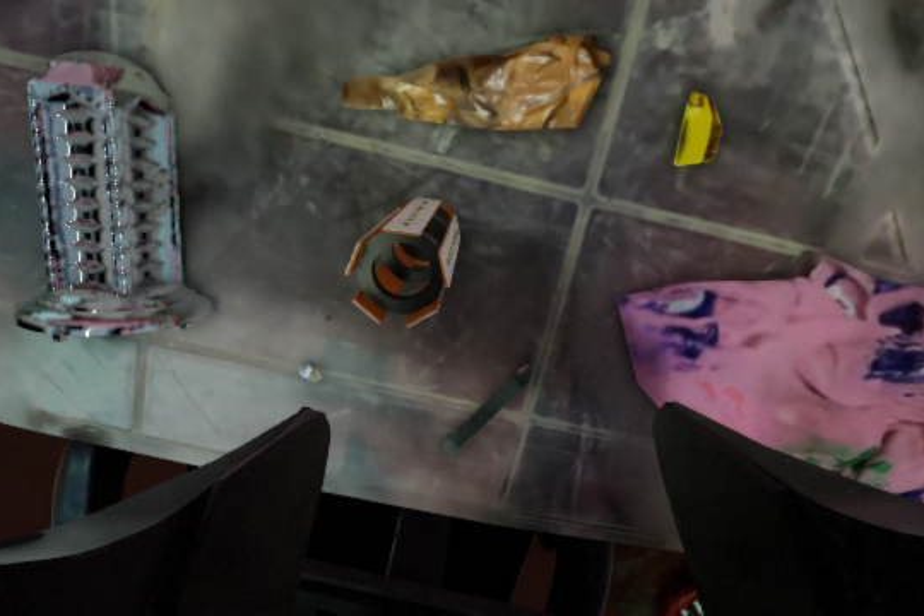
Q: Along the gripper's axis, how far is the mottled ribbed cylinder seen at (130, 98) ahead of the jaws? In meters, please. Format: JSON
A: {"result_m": 0.185}
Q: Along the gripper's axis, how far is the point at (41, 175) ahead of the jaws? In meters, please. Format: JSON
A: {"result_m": 0.157}
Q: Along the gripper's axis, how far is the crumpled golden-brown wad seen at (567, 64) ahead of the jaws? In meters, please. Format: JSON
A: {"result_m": 0.197}
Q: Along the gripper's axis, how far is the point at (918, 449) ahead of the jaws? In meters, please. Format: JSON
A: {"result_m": 0.075}
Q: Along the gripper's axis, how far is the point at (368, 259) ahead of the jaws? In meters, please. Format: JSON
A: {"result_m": 0.089}
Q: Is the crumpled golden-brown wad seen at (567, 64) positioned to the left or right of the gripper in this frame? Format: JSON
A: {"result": "right"}
